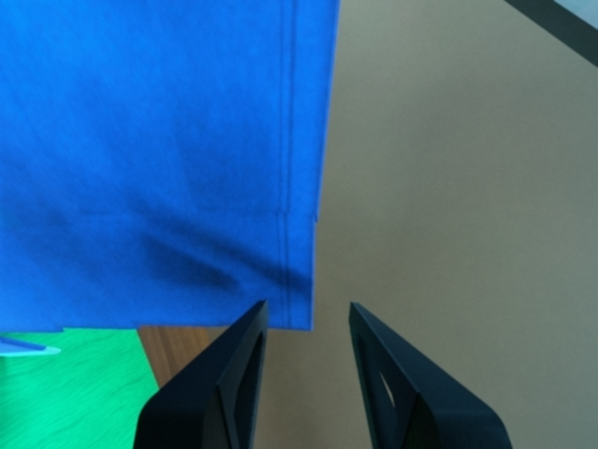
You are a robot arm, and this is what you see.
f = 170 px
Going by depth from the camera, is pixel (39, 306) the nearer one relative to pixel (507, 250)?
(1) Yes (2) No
1
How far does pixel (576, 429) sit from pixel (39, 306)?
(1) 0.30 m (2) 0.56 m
2
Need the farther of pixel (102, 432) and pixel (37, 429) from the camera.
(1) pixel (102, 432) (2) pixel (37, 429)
1
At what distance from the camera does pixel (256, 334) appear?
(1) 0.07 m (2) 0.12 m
1
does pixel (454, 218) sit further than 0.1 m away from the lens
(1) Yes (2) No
1
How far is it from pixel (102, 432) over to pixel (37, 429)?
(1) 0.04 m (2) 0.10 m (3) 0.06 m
3
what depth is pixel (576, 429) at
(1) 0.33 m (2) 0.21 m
2
